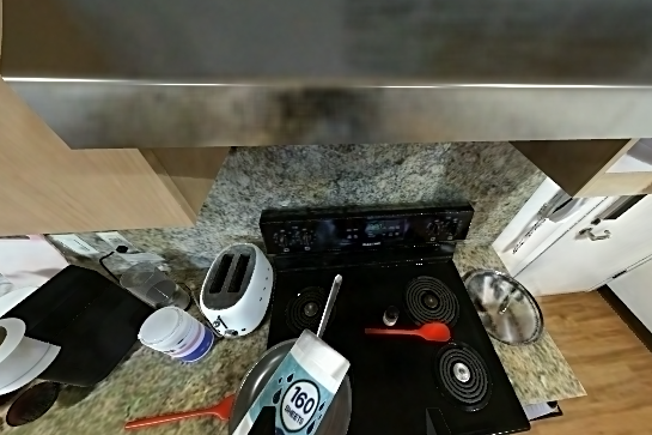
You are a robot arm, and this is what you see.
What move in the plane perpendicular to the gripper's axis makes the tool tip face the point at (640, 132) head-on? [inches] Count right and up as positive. (+9.3, +7.6)
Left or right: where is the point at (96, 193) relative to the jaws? left
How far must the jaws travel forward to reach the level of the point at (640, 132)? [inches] 0.9
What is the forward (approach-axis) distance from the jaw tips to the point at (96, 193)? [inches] 6.3
